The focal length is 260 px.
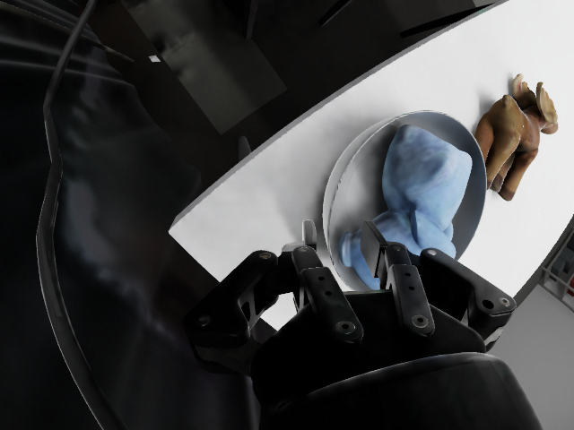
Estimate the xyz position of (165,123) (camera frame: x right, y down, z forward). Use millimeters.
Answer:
(-552, -417, 1033)

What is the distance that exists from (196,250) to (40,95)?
55.5 cm

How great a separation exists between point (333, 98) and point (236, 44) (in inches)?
40.51

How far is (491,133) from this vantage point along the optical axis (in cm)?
22.3

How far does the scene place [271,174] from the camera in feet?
0.731

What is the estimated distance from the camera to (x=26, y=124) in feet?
0.931

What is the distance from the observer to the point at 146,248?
460mm

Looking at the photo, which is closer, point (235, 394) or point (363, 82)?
point (363, 82)

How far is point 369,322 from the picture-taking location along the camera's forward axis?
0.081 meters

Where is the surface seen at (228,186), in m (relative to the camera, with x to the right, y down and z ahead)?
(-0.051, -0.025, 0.220)

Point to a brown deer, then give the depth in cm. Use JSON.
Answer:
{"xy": [503, 126], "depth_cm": 20.5}

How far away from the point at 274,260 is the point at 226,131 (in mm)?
1095

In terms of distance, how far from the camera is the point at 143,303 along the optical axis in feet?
1.181

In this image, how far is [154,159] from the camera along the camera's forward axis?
0.790 m

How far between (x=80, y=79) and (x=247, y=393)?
91.0cm

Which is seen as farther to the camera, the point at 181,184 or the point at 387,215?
the point at 181,184

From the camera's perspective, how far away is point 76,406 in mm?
149

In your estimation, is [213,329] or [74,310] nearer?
[213,329]
